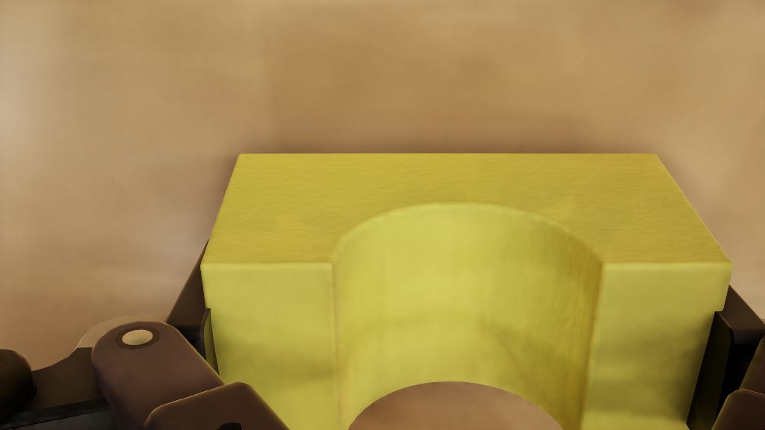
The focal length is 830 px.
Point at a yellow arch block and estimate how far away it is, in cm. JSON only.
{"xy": [595, 295], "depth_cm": 12.1}
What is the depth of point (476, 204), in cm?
13.3
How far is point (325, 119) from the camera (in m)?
0.16
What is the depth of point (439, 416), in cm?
19.6
